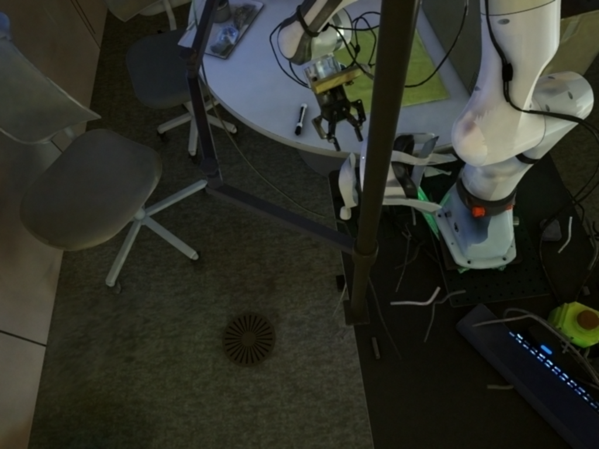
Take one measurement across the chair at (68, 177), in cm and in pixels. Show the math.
True span ≈ 48.6 cm
Edge pixels: (26, 229), (108, 129)
Span in the image = √((108 − 26)² + (229 − 129)²) = 129 px
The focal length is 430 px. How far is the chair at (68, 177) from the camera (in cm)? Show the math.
Depth = focal length × true span / span in the image = 430 × 48.6 / 129 = 162.0 cm
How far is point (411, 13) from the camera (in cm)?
30.0
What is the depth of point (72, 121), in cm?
166.4
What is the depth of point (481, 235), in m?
0.950
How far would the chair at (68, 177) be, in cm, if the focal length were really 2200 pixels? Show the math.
Depth = focal length × true span / span in the image = 2200 × 48.6 / 129 = 828.8 cm
